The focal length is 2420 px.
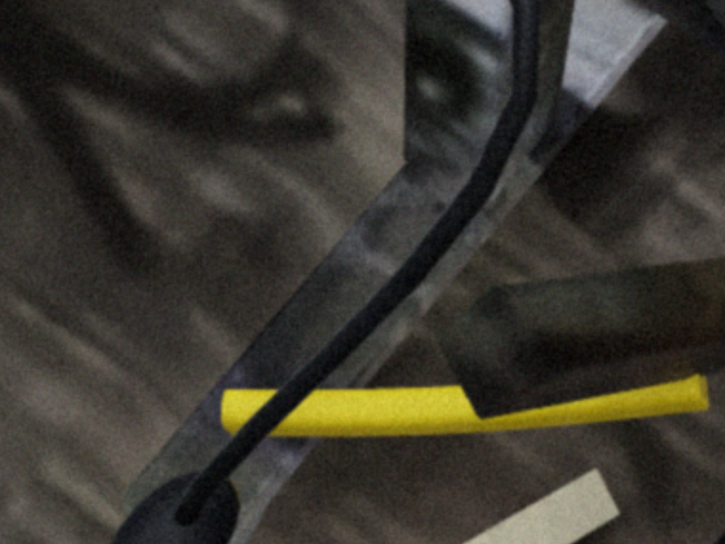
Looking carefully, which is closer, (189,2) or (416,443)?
(416,443)

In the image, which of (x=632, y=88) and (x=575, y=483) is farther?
(x=632, y=88)

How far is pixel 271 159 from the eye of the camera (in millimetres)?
1457

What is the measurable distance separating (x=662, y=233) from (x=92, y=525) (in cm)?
37.7

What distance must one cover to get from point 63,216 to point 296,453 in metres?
0.236

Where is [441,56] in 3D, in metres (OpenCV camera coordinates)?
(0.040, -0.109, 1.219)

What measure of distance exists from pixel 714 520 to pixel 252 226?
32.1 cm

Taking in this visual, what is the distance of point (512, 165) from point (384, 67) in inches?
6.37

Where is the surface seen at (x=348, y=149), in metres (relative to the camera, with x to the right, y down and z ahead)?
(-0.009, -0.074, 1.459)

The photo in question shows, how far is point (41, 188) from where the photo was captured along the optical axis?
4.764 feet

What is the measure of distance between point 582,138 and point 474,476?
221 mm

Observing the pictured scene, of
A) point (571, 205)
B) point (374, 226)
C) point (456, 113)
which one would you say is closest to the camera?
point (456, 113)

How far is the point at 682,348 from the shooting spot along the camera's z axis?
19.43 inches

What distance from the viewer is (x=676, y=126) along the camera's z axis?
146.2 centimetres

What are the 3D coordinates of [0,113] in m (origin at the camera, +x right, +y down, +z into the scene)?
(-0.220, -0.096, 1.469)

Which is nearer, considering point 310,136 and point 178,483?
point 178,483

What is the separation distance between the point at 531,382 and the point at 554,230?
3.227ft

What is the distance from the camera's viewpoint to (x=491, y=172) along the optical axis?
440mm

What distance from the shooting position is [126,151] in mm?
1460

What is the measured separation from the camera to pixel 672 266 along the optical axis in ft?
1.662

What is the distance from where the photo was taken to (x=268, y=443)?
1.310 m

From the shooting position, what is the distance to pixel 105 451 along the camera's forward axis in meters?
1.395

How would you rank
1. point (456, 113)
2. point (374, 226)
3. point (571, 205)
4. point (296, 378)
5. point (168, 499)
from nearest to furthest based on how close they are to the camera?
1. point (296, 378)
2. point (168, 499)
3. point (456, 113)
4. point (374, 226)
5. point (571, 205)
